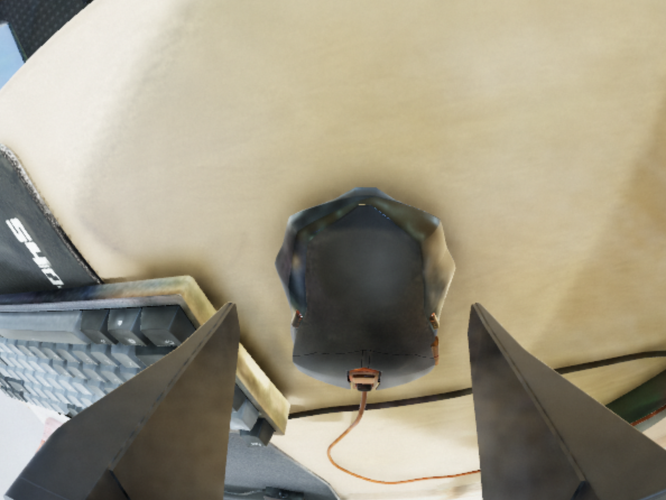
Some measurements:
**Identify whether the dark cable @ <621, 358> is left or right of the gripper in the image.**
right

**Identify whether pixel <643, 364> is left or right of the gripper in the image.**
right

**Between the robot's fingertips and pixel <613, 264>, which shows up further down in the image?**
the robot's fingertips

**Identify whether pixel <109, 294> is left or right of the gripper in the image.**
left

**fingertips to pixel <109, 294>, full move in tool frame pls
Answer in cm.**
left by 12.1 cm; down by 1.3 cm; forward by 3.6 cm

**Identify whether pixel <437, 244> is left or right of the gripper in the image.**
right

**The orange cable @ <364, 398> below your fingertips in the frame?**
yes

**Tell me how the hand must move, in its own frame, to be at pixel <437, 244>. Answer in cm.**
right by 2.9 cm; up by 1.8 cm; forward by 2.0 cm

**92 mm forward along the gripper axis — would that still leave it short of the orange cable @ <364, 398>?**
no

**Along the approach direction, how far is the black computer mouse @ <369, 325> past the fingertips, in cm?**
0.7 cm

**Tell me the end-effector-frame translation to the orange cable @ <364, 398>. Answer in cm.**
right by 0.3 cm; down by 9.6 cm; forward by 7.2 cm

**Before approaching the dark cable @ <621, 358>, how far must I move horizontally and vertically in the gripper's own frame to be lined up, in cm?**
right by 17.5 cm; down by 7.8 cm

